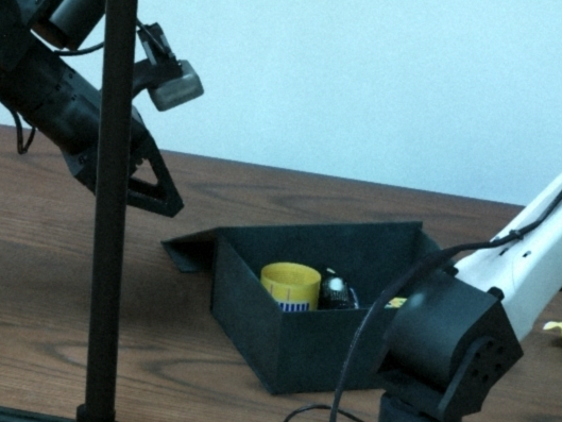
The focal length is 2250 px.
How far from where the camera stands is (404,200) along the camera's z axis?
2393mm

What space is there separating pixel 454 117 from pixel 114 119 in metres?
0.858

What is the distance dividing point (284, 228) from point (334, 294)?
0.276 ft

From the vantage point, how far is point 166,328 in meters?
2.009

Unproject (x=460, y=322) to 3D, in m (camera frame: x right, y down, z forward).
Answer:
(0.130, 0.081, 1.637)

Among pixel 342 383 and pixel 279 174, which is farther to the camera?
pixel 279 174

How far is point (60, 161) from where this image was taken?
241.0 centimetres

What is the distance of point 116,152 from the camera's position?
1.634 m

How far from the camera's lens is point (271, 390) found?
1899 mm

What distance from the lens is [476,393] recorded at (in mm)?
1646

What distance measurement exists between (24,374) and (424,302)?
0.397 metres

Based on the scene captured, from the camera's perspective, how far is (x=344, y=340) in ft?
6.226

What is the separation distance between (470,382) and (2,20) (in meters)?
0.464

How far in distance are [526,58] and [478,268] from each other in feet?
2.458

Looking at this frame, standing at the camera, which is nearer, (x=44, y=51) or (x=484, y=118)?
(x=44, y=51)

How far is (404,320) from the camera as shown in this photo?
1666 millimetres

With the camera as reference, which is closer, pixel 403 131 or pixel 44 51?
pixel 44 51

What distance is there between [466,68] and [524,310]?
77.4cm

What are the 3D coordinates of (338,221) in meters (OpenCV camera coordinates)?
(0.059, 0.011, 2.312)

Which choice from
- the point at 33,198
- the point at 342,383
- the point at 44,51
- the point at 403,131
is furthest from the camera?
the point at 403,131

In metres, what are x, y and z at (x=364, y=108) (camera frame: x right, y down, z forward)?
(0.091, -0.111, 2.446)

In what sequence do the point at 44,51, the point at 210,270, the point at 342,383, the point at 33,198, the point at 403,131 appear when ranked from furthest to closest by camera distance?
the point at 403,131 > the point at 33,198 > the point at 210,270 > the point at 44,51 > the point at 342,383

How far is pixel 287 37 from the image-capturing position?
2.439 m
